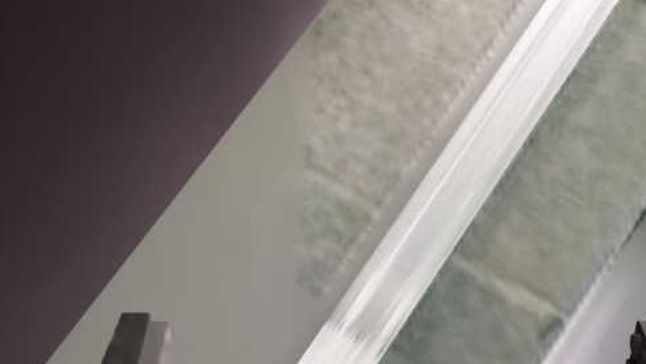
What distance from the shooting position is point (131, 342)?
6.03 inches

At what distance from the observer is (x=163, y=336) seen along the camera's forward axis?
6.14 inches

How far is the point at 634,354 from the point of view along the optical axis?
158mm

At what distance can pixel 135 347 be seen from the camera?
0.152m

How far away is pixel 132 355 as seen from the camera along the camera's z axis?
0.151m
